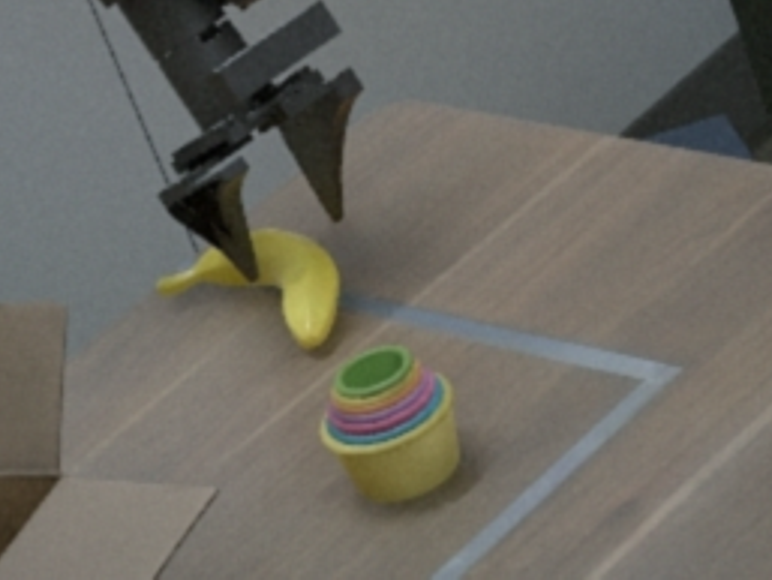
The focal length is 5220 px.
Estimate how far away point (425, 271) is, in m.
3.445
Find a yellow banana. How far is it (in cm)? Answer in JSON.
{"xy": [313, 283], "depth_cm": 341.1}
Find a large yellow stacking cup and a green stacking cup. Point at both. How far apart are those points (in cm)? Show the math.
Large yellow stacking cup: pixel (428, 449), depth ≈ 318.6 cm
Green stacking cup: pixel (358, 377), depth ≈ 321.4 cm
Difference in the image plane ≈ 6.0 cm
Depth difference = 321.4 - 318.6 = 2.8 cm
Distance = √(difference in the image plane² + depth difference²) = √(6.0² + 2.8²) = 6.6 cm
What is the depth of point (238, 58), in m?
3.345
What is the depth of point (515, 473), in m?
3.189
